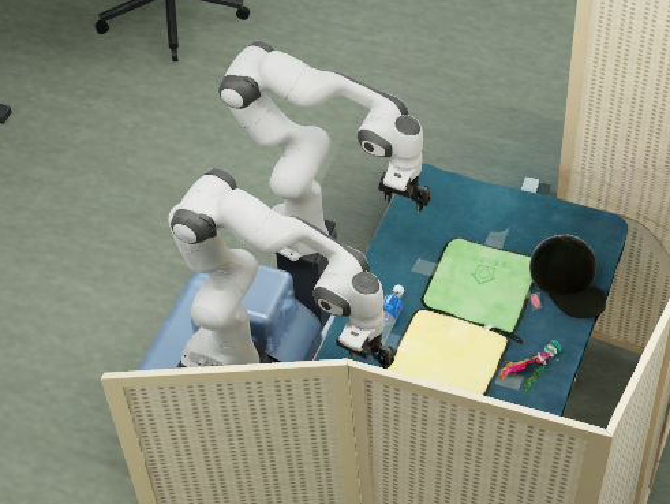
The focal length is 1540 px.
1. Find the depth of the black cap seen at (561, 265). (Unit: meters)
roughly 4.44 m
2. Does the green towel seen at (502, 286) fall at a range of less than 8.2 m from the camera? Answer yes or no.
yes
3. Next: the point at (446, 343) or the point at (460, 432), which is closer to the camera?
the point at (460, 432)
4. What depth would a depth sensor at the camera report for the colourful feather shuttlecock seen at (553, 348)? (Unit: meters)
roughly 4.35 m
